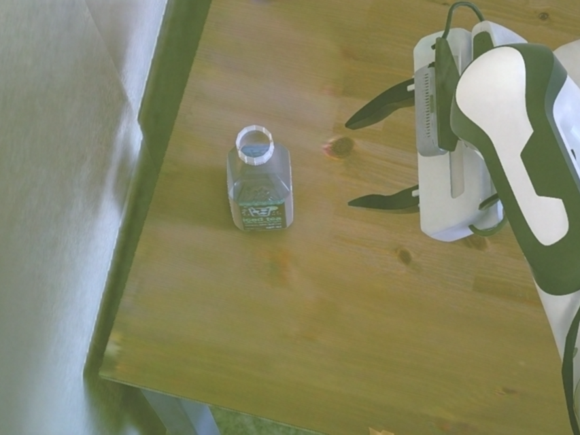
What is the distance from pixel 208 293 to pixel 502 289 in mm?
317

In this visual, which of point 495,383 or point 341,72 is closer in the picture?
point 495,383

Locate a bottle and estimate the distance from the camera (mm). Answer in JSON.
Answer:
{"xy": [252, 162], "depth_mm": 1317}

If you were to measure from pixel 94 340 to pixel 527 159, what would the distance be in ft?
2.100

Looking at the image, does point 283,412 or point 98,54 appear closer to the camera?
point 98,54

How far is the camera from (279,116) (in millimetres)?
1525

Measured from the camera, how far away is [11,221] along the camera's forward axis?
1123 mm

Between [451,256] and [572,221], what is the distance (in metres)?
0.521

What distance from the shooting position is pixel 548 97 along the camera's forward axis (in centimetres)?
103.9

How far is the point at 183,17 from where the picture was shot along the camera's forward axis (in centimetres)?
170.9

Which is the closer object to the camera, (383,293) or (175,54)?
(383,293)

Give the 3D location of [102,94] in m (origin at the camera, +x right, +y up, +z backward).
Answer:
(-0.183, 0.121, -1.323)

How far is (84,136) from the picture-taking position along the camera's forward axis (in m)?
1.289

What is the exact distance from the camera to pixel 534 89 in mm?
1041

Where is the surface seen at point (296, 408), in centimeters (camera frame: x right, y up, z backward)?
(0.6, -20.0, -142.3)

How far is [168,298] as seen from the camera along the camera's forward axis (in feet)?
4.801

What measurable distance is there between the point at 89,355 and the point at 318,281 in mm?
261

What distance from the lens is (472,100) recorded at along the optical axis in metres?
1.067
